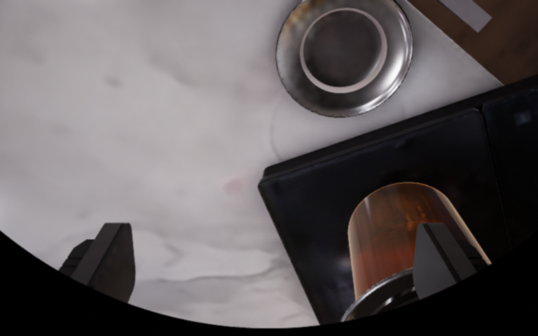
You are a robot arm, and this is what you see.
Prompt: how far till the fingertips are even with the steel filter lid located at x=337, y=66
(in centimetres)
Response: About 15.1 centimetres, forward only.

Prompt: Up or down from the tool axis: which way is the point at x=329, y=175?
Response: To aim directly at the point at x=329, y=175, the end effector must shift, in its own frame, down.

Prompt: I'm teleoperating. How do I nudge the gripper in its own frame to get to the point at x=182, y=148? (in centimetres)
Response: Go 5.3 centimetres left, 2.2 centimetres down and 15.9 centimetres forward.

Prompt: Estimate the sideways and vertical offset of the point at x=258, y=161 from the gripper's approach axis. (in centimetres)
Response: Aligning the claw with the point at x=258, y=161 in the gripper's frame takes 0.8 centimetres left and 3.0 centimetres down.

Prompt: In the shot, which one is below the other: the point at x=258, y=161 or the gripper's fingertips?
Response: The gripper's fingertips appear below the point at x=258, y=161 in the shot.

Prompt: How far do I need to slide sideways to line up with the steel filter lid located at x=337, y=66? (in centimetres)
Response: Should be 3.6 centimetres right.

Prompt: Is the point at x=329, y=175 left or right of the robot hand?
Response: I'm going with right.

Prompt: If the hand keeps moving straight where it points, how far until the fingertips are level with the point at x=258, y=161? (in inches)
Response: 6.3 inches from the fingertips.

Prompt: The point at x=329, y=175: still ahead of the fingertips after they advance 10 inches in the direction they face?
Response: No

